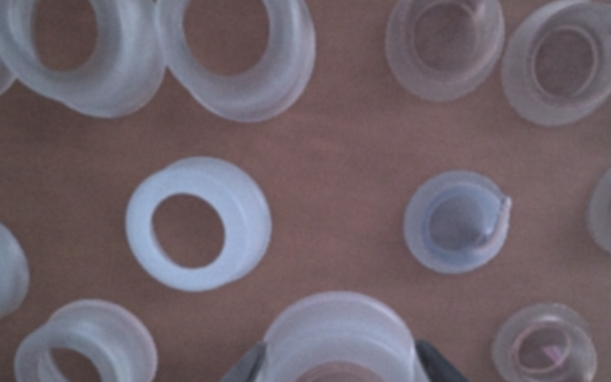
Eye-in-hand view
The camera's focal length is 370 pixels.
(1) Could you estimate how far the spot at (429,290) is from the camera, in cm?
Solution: 12.6 cm
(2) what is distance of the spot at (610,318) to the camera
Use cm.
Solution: 11.7 cm
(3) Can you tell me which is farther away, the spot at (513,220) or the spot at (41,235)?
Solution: the spot at (41,235)
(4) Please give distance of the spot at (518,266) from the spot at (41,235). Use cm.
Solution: 17.1 cm
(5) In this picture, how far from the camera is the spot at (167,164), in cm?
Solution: 13.5 cm
